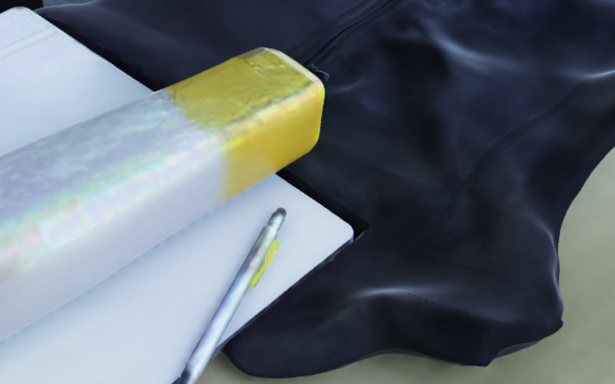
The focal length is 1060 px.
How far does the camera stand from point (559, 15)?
0.745 metres

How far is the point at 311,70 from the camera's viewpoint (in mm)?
686

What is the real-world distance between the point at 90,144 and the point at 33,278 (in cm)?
7.5

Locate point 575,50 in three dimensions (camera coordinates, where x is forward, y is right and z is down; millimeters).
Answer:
(721, 184, -98)

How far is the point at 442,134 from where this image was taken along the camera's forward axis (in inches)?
25.06

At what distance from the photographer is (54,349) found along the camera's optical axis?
522 millimetres

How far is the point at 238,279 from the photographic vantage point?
544 mm

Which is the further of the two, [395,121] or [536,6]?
[536,6]

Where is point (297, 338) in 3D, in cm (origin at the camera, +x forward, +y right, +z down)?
(51.8, -0.5, 7.2)

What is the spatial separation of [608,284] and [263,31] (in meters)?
0.290

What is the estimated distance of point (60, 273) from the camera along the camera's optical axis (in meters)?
0.506

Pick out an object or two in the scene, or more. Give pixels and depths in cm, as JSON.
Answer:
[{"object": "pen", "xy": [242, 278], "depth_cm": 54.4}, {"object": "long wrapped package", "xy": [75, 233], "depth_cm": 50.2}]

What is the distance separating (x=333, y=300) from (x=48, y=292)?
138mm

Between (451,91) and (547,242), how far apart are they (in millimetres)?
147

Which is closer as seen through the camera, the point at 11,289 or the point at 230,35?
the point at 11,289

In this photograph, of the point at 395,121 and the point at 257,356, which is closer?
the point at 257,356

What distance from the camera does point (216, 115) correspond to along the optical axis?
0.558 metres

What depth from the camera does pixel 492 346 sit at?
478 mm
